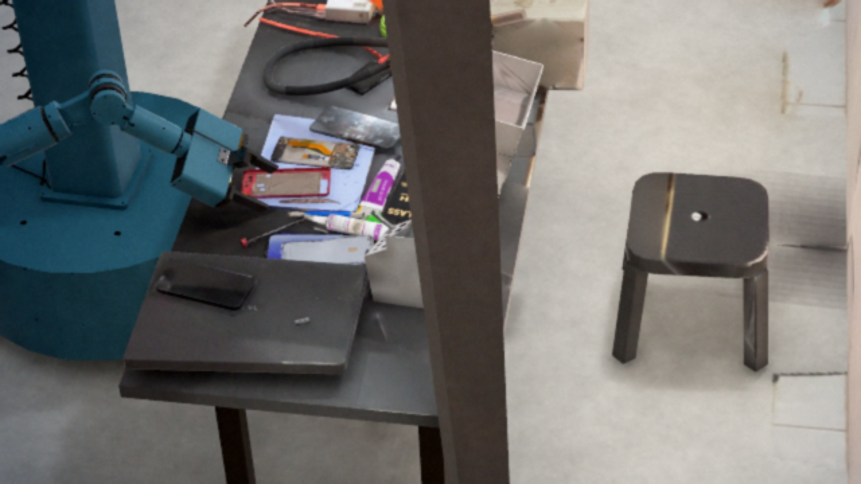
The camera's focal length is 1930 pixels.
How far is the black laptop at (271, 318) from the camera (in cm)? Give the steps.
True size ≈ 34.4 cm
Endpoints: (140, 309), (356, 324)
Size in the image = √((356 - 140)² + (324 - 309)²) = 217 px
Depth = focal length · true size / size in the image = 1930 · 34.4 / 217 = 306.0 cm
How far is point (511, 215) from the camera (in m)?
3.237
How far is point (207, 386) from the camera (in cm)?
295.7
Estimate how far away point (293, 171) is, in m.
3.334
